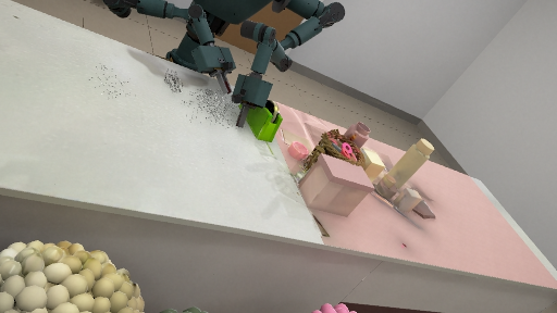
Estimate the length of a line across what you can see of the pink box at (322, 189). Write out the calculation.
Actual span ≈ 17.9 cm
Opposite edges: (303, 177), (353, 210)
Span in the image = √((353 - 303)² + (210 - 177)²) = 60 px
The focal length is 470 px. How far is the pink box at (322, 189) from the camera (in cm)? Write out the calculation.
Distance = focal length × actual span / span in the image = 470 × 17.9 / 60 = 140.2 cm
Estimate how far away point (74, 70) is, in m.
1.20
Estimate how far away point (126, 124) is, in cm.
115.3
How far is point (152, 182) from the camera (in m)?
1.05
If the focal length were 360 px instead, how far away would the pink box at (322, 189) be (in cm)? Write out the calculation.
Distance = focal length × actual span / span in the image = 360 × 17.9 / 60 = 107.4 cm
